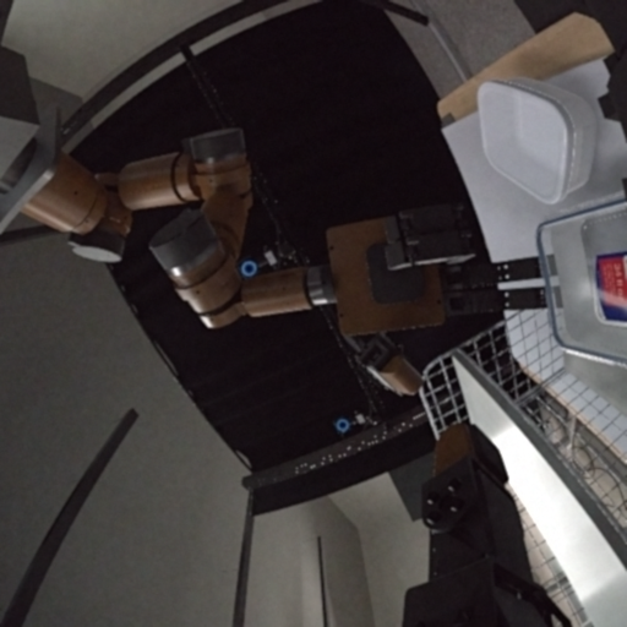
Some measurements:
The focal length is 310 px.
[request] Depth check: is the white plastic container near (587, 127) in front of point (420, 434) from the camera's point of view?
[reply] Yes
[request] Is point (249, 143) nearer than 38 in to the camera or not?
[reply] No
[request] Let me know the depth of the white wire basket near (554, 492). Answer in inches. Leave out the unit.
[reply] 6.3
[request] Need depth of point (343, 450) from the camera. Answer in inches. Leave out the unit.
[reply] 56.7
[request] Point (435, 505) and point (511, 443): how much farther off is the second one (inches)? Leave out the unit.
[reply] 6.4
